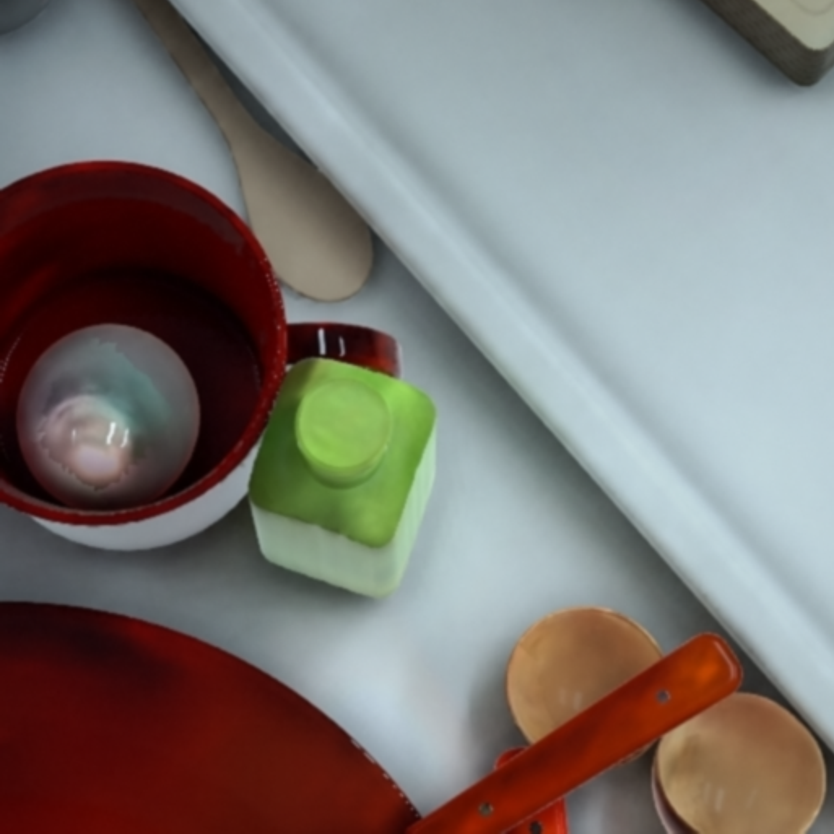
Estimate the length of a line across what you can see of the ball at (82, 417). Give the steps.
Real size ≈ 4.6 cm
Edges: (16, 417), (199, 417)
Size in the image = 199 - 16 = 183 px
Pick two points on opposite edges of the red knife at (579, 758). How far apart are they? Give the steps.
Real size ≈ 1.5 cm
Edges: (558, 726), (592, 778)
Size in the image = √((592 - 558)² + (778 - 726)²) = 62 px
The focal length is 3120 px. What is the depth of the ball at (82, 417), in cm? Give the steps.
Depth = focal length · real size / size in the image = 3120 · 4.6 / 183 = 78.4 cm
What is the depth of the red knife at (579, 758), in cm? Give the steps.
Depth = focal length · real size / size in the image = 3120 · 1.5 / 62 = 75.5 cm
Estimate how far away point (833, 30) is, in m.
0.826
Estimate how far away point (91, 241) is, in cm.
80.3
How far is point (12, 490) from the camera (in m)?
0.747
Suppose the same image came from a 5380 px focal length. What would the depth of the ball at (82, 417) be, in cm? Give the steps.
Depth = focal length · real size / size in the image = 5380 · 4.6 / 183 = 135.2 cm
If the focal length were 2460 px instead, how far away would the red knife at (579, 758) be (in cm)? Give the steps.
Depth = focal length · real size / size in the image = 2460 · 1.5 / 62 = 59.5 cm
